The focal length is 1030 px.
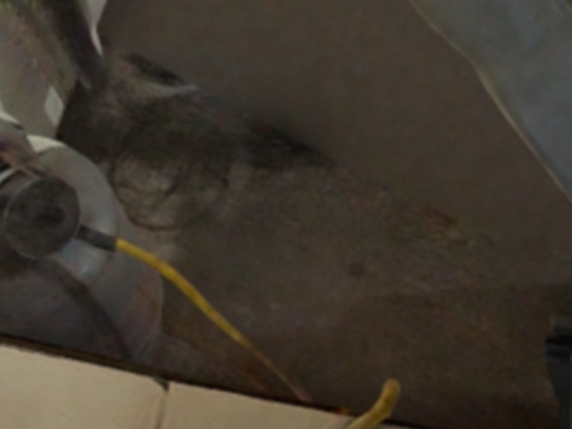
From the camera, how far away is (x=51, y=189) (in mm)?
1413

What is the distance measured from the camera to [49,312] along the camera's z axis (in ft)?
5.01

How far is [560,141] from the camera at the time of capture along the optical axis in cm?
84.1

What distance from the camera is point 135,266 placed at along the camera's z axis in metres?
1.69

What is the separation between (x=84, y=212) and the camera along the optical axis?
1504 mm

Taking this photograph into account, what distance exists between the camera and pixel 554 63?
0.82 meters

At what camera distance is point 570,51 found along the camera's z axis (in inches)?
32.09

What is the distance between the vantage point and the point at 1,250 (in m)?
1.45
